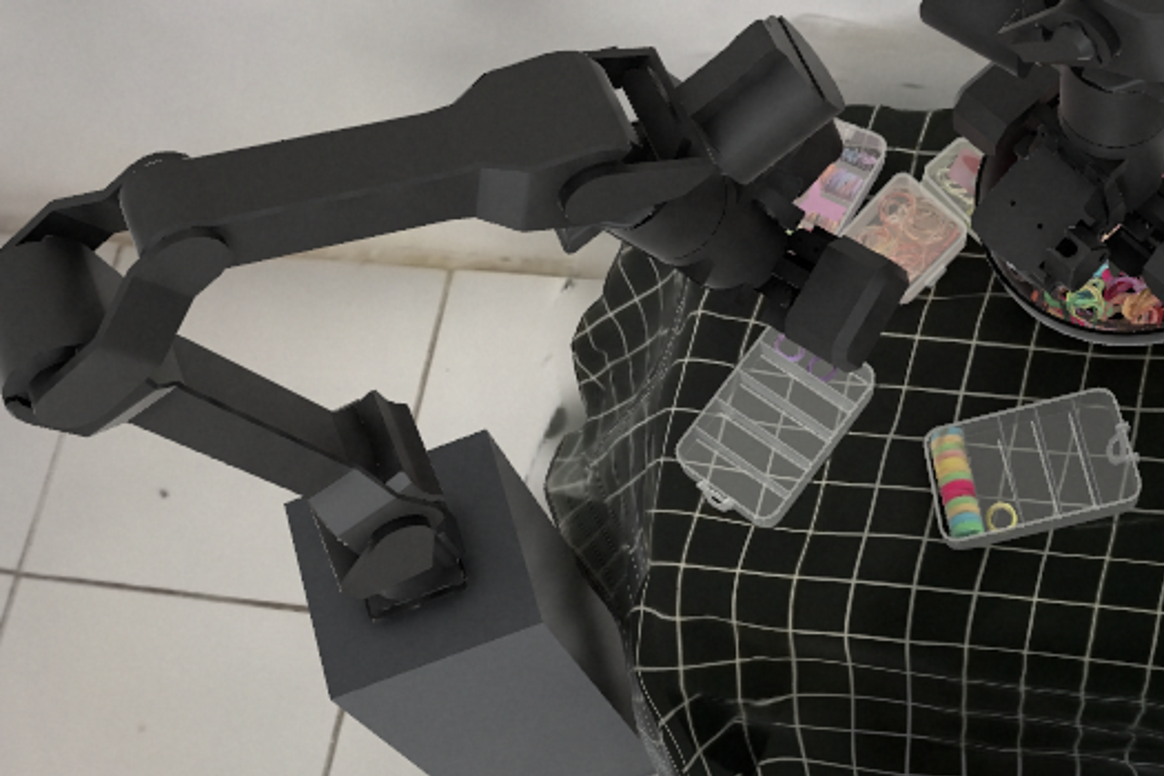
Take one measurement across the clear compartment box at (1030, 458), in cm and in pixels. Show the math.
Actual size: about 8.0 cm
Endpoints: (1018, 405), (1047, 529)
Size in pixels = sqrt((1047 - 1018)^2 + (529 - 405)^2) = 127 px
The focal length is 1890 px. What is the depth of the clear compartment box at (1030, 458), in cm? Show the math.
Depth = focal length * actual size / size in pixels = 1890 * 8.0 / 127 = 119.1 cm
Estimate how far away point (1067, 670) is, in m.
1.100
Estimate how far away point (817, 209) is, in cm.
119.7
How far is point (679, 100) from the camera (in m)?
0.898
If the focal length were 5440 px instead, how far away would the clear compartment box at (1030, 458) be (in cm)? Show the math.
Depth = focal length * actual size / size in pixels = 5440 * 8.0 / 127 = 342.7 cm
